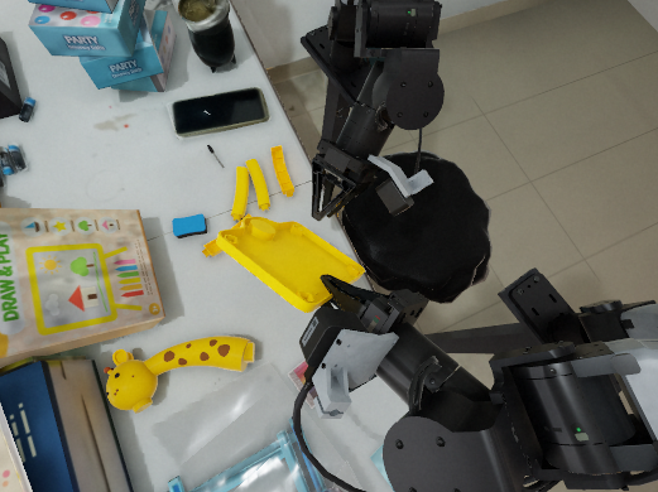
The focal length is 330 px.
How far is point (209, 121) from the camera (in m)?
0.601
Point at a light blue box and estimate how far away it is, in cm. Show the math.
Location: (114, 41)
Edges: (44, 45), (143, 8)
Size in the image = √((143 − 44)² + (45 − 8)²) = 106 px
True size ≈ 15.7 cm
Distance from the camera = focal length × true size / size in the image = 330 × 15.7 / 106 = 48.9 cm
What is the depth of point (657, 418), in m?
0.192
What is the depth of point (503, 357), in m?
0.252
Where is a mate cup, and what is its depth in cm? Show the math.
Location: (205, 39)
Edges: (189, 36), (229, 21)
Size in the image = √((229 − 189)² + (36 − 21)²) = 43 px
True size ≈ 7.5 cm
Distance from the camera = focal length × true size / size in the image = 330 × 7.5 / 43 = 57.6 cm
